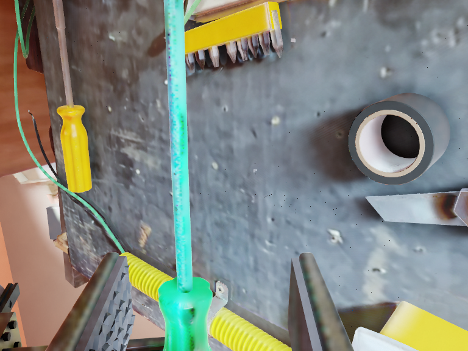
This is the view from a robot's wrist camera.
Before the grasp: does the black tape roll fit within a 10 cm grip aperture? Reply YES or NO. YES.
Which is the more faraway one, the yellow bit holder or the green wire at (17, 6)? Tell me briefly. The green wire is the farther one.
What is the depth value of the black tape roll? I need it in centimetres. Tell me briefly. 19.9 cm.
